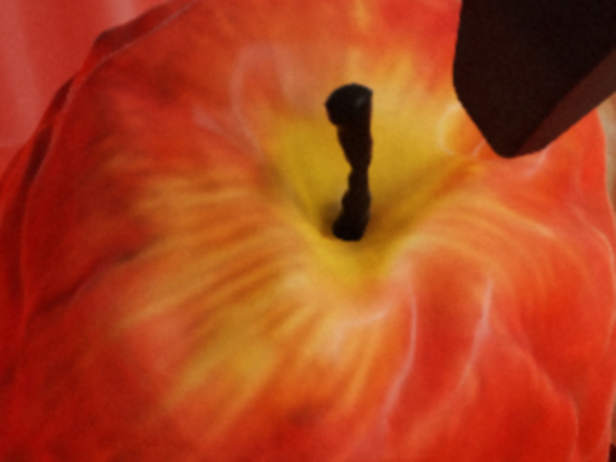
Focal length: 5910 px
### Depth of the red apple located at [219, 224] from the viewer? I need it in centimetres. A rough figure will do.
56

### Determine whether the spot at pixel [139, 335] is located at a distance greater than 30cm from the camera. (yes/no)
yes

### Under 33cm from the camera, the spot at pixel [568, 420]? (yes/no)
no

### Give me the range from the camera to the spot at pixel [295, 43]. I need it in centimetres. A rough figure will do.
58

